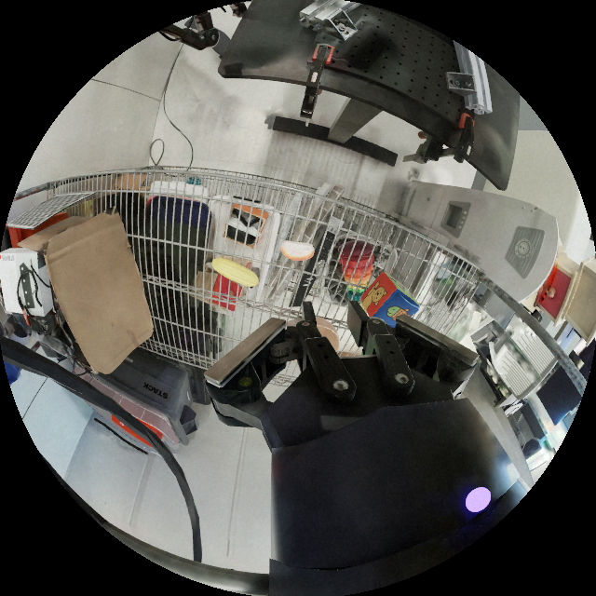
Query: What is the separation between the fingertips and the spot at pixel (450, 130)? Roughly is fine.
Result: Roughly 39 centimetres
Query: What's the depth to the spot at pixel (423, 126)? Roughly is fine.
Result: Roughly 21 centimetres
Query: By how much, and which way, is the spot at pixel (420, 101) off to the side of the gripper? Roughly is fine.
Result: Right: 17 centimetres
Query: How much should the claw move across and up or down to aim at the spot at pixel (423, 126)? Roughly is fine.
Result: Right: 18 centimetres, then up: 26 centimetres
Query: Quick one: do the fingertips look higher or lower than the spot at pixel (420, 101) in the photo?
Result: Lower
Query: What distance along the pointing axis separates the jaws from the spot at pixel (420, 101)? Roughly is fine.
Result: Roughly 12 centimetres
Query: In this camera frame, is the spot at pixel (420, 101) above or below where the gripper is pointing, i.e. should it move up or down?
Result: Up
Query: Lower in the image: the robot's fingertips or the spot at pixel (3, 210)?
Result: The robot's fingertips
